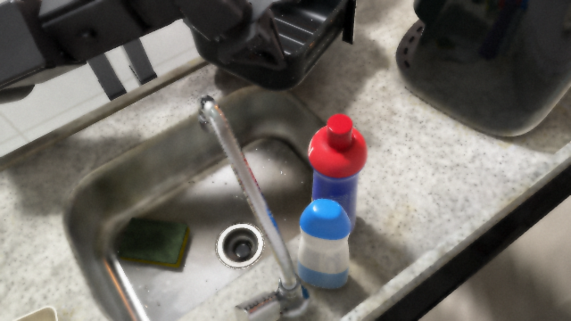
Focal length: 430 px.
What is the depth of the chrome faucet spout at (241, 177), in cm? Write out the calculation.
Physical size ≈ 22.5 cm
Edges: (200, 96), (296, 282)
Size in pixels = sqrt((296 - 200)^2 + (282 - 96)^2) = 209 px
Depth = focal length * physical size / size in pixels = 430 * 22.5 / 209 = 46.3 cm
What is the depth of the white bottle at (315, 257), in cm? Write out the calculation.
Physical size ≈ 6.1 cm
Edges: (298, 256), (348, 259)
Size in pixels = sqrt((348 - 298)^2 + (259 - 256)^2) = 50 px
Depth = focal length * physical size / size in pixels = 430 * 6.1 / 50 = 52.5 cm
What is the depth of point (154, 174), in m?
0.809
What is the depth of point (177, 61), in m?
1.985
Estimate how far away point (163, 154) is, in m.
0.782
